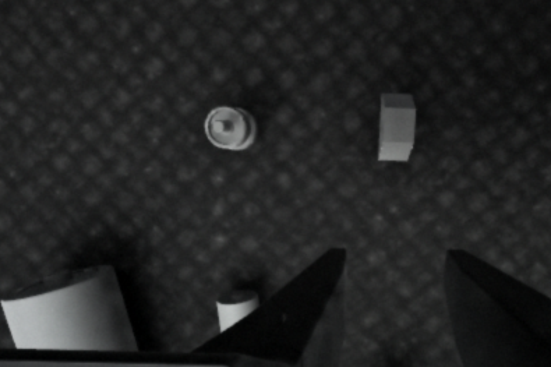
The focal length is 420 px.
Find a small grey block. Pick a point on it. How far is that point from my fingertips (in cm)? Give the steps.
Where the fingertips would meet: at (395, 268), depth ≈ 10.9 cm
Small grey block: at (399, 129), depth ≈ 12.3 cm
Forward = object depth − fingertip depth = 12.3 − 10.9 = 1.4 cm
Right of the fingertips ≈ 0.3 cm
Down from the fingertips ≈ -3.9 cm
Distance = √(forward² + right² + down²) = √(1.4² + 0.3² + (-3.9)²) = 4.2 cm
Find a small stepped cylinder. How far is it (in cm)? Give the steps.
Position in the image: (235, 130)
Opposite edges: (205, 127), (258, 127)
Apparent span = 258 − 205 = 53 px
True span ≈ 1.8 cm
Depth = focal length × true span / apparent span = 420 × 1.8 / 53 = 14.3 cm
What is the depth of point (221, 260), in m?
0.158
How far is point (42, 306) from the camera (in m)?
0.128
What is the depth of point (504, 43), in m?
0.143
